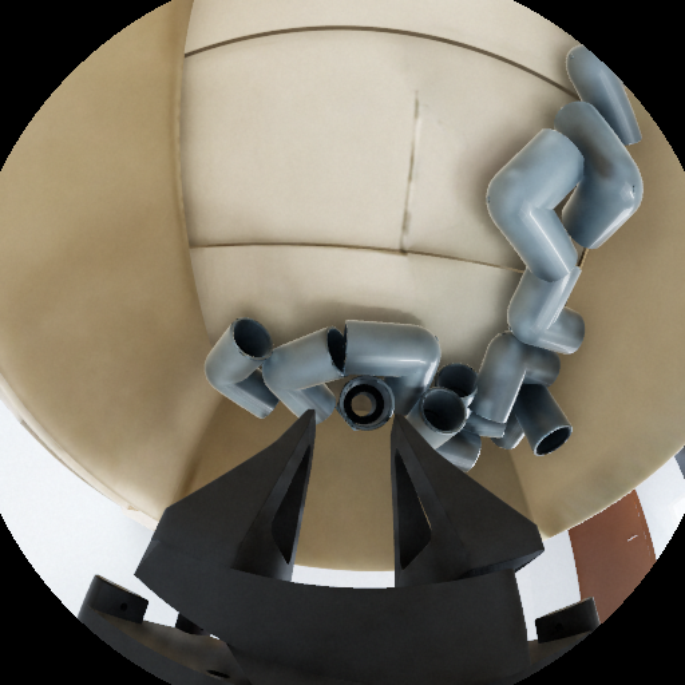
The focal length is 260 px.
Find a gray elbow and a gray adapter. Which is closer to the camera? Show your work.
Gray elbow: at (598, 212), depth: about 5.6 cm
Gray adapter: at (377, 416), depth: about 13.3 cm
Depths: 5.6 < 13.3
Answer: gray elbow
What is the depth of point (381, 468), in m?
0.140
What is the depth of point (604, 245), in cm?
7.9
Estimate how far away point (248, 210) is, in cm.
10.3
